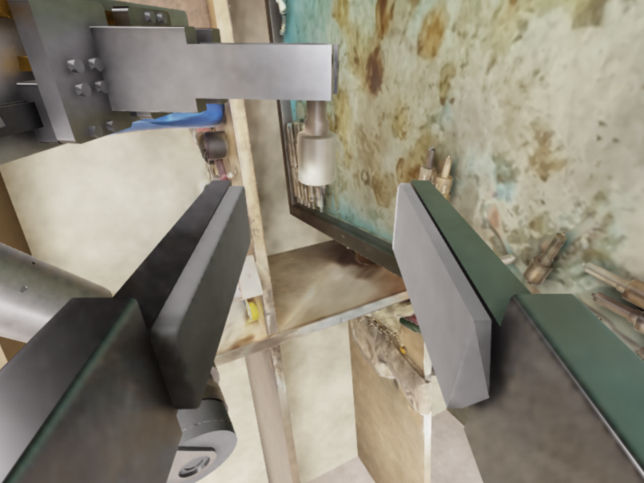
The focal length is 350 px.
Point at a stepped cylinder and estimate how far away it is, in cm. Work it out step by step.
Position in the image: (310, 156)
Edges: (297, 143), (336, 143)
Span in pixels = 336 - 297 = 39 px
Actual span ≈ 1.3 cm
Depth = focal length × actual span / span in pixels = 350 × 1.3 / 39 = 11.7 cm
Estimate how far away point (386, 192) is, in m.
0.433
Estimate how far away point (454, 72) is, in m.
0.302
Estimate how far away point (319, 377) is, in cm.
140.6
